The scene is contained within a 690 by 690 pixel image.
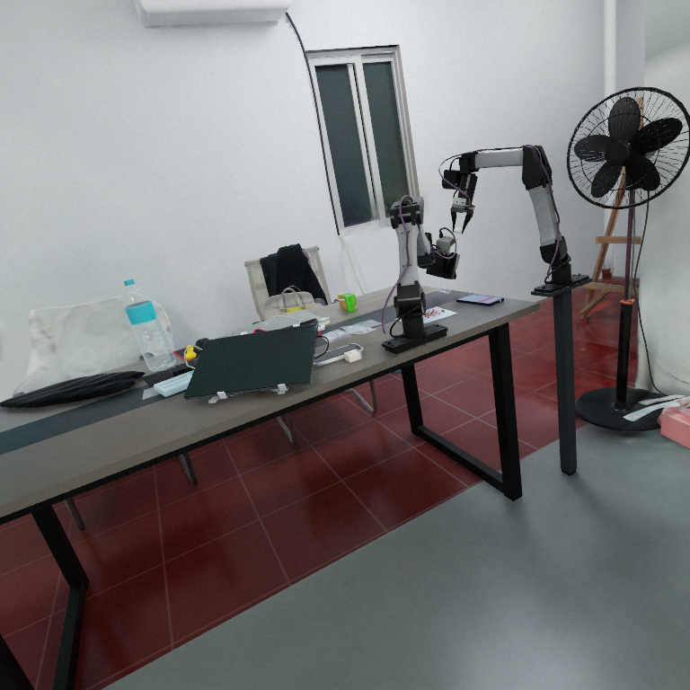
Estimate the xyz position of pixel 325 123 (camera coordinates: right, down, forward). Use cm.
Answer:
(-12.9, -148.3, 291.4)

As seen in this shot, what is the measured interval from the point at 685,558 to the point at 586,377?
1.279m

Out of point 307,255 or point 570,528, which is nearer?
point 570,528

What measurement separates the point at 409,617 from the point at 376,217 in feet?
8.495

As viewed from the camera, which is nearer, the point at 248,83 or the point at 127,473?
the point at 127,473

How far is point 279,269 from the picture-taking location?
247.7 cm

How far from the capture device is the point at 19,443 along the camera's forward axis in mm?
1167

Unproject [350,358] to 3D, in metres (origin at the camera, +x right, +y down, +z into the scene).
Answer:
(0.017, 0.040, 1.245)

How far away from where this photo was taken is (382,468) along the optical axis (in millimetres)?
2031

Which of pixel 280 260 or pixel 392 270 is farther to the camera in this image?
pixel 392 270

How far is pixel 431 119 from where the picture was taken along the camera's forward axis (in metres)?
3.132

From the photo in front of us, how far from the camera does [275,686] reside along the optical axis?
3.909 ft

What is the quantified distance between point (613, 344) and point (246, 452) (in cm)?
237.5

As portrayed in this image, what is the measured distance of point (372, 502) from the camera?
182.1cm

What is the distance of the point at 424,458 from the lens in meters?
2.039

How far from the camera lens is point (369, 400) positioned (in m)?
2.726

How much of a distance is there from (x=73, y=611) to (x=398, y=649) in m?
1.141
